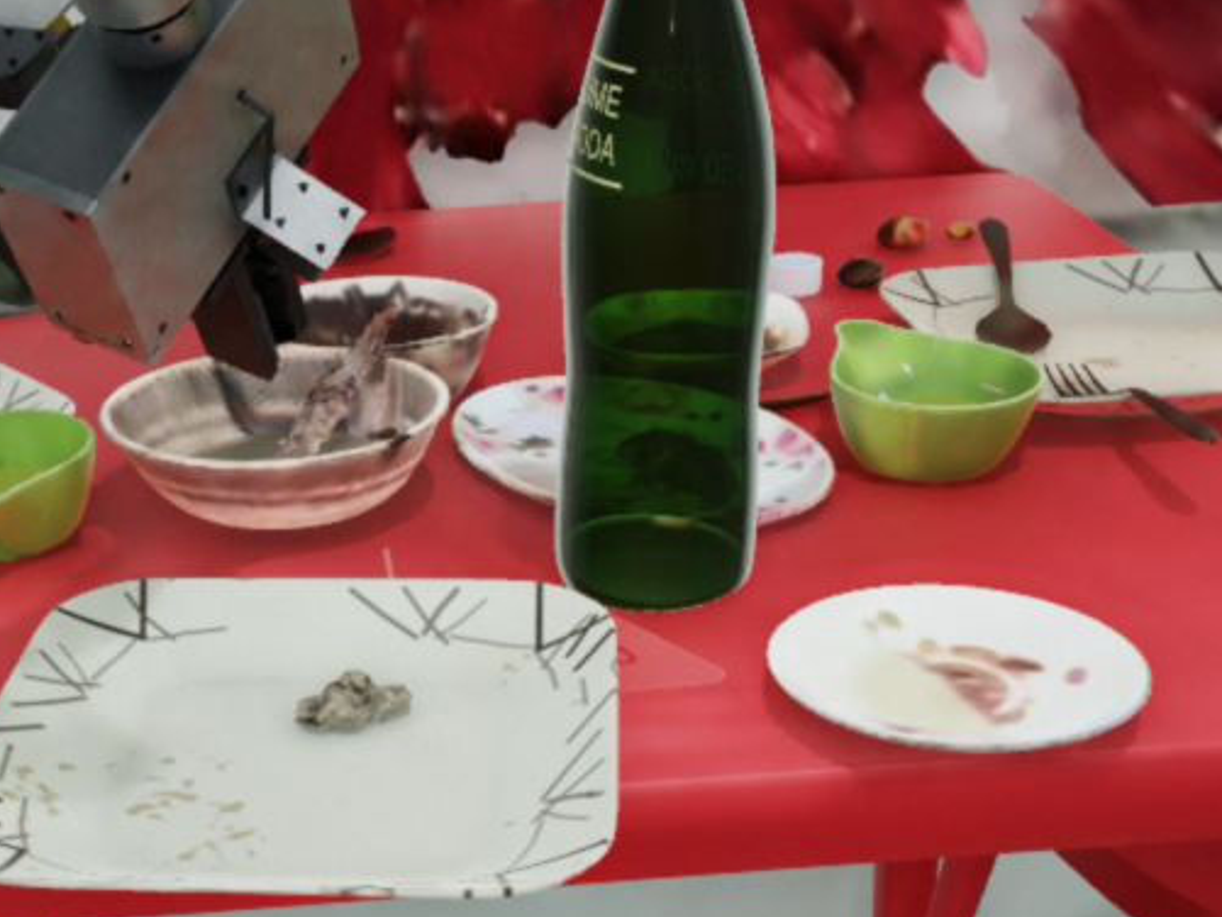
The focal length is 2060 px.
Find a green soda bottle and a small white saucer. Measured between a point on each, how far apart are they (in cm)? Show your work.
Green soda bottle: at (635, 435), depth ≈ 76.0 cm
Small white saucer: at (967, 654), depth ≈ 74.0 cm
Offset across the image ≈ 14.1 cm
Depth offset = 76.0 − 74.0 = 2.0 cm
Distance = √(offset across the image² + depth offset²) = √(14.1² + 2.0²) = 14.2 cm
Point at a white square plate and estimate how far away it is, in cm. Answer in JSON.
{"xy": [215, 679], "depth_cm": 75.0}
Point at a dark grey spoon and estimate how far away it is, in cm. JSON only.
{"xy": [993, 232], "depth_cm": 112.4}
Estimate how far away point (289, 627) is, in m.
0.762
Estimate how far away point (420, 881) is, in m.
0.613
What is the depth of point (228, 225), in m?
0.689
